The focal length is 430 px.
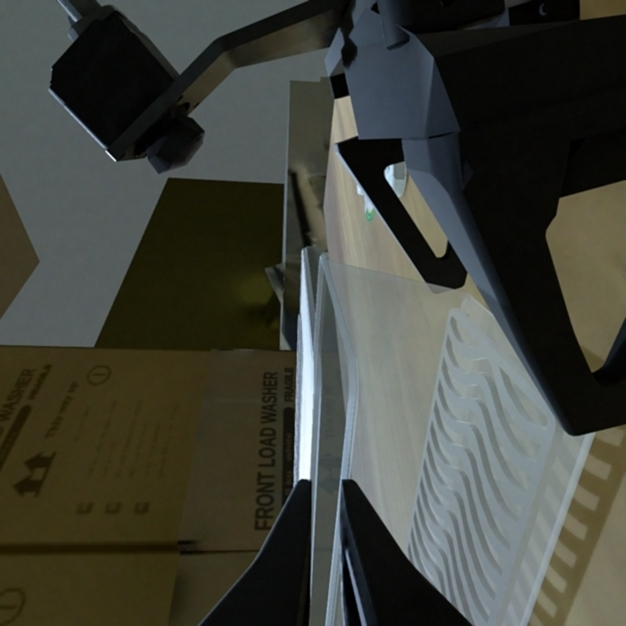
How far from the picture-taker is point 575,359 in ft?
0.285

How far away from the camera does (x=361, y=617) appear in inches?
2.56

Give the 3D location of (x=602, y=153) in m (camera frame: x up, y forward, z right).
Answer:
(0.024, 0.066, 0.044)

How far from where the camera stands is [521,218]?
64 mm

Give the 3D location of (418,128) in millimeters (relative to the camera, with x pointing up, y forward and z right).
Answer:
(27, 64, 16)

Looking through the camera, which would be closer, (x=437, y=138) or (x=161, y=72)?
(x=437, y=138)

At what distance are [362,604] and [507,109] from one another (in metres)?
0.072

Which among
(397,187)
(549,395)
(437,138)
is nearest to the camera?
(437,138)

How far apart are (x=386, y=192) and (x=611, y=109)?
126 millimetres

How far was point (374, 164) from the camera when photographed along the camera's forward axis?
0.175 metres

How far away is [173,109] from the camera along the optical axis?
11.3cm

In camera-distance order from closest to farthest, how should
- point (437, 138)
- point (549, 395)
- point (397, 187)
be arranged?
point (437, 138) → point (549, 395) → point (397, 187)

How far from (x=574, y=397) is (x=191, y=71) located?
0.376ft

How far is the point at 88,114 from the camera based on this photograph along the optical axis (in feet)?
0.347

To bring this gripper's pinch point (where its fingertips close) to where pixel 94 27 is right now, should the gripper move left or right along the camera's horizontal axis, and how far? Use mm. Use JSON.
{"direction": "left", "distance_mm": 53}

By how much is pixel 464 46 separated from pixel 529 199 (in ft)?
0.072

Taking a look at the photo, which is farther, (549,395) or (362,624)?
(549,395)

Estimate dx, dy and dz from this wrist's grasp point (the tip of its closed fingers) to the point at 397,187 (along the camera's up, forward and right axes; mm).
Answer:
(136, 216, 59)

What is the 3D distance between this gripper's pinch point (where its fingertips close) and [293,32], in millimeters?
111

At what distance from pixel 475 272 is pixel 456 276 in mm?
120

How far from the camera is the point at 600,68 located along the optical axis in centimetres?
5.4

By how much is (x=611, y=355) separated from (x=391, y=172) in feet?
0.824

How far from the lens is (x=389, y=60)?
3.19 inches

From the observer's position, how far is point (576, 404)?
9.4 centimetres

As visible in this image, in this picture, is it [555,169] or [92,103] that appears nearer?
[555,169]

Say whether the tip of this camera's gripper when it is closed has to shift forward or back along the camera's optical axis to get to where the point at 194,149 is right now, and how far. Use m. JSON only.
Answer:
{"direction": "forward", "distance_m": 0.019}

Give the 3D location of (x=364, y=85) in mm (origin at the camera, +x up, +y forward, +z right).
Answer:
(52, 100, 12)
